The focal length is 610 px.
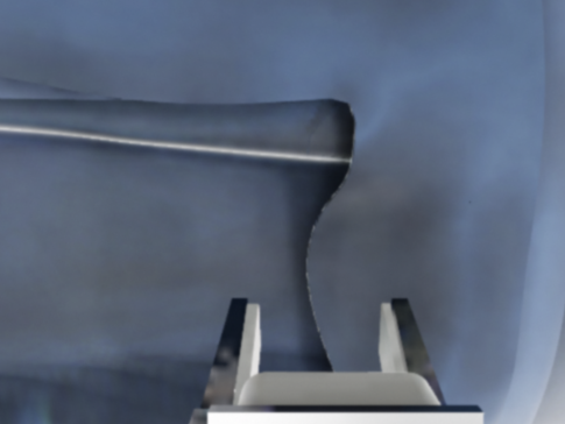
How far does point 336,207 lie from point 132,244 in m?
0.061

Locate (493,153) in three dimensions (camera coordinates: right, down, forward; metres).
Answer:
(0.057, -0.016, 0.162)

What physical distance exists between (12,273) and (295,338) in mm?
90

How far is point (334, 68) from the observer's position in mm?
143

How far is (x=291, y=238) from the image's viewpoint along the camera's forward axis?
0.187 metres

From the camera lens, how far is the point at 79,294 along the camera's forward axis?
18.3cm

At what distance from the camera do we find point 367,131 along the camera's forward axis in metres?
0.148

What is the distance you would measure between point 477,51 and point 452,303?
0.075m

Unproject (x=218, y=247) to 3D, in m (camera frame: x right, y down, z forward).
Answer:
(-0.019, 0.011, 0.184)

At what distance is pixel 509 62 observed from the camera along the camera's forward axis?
0.157 m

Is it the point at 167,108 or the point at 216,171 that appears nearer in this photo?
the point at 167,108

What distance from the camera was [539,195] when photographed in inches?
6.76

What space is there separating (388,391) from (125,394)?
146 millimetres

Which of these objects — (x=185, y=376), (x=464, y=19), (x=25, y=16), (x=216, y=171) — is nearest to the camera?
(x=25, y=16)

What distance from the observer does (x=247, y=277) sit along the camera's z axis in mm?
190

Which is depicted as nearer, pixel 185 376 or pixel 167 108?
pixel 167 108

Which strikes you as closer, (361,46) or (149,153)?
(361,46)

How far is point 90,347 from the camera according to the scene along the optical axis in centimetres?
19.4

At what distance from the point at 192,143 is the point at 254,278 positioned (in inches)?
2.25

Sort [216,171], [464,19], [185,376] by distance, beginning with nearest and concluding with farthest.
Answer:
[464,19] < [216,171] < [185,376]

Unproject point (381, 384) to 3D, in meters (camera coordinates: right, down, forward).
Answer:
(0.012, 0.020, 0.071)

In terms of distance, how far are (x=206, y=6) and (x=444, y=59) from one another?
6.0 cm

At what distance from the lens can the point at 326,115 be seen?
0.501ft
